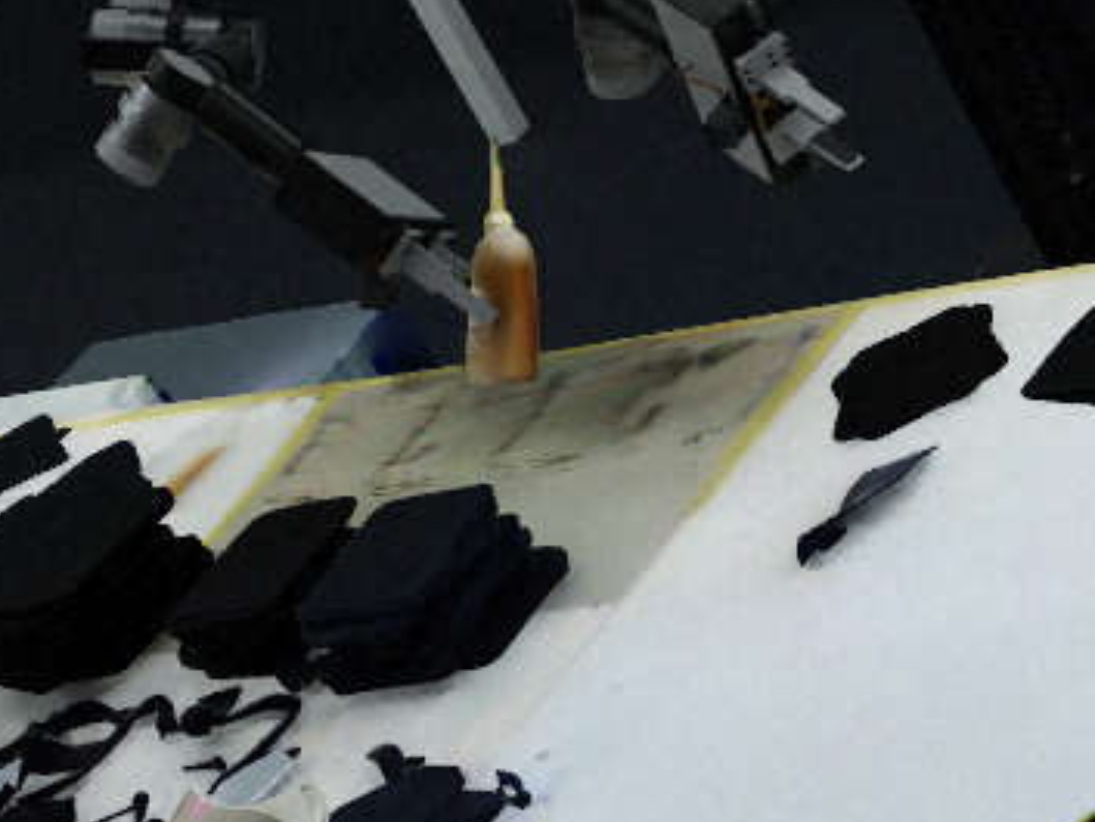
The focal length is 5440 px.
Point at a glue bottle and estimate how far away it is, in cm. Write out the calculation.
Pixel: (516, 330)
Opposite edges: (502, 227), (502, 383)
Apparent span = 383 - 227 = 156 px
True span ≈ 11.1 cm
Distance from the camera = focal length × true span / apparent span = 5440 × 11.1 / 156 = 387.1 cm
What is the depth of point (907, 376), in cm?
370.1
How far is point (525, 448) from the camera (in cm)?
394.9
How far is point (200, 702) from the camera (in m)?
3.864
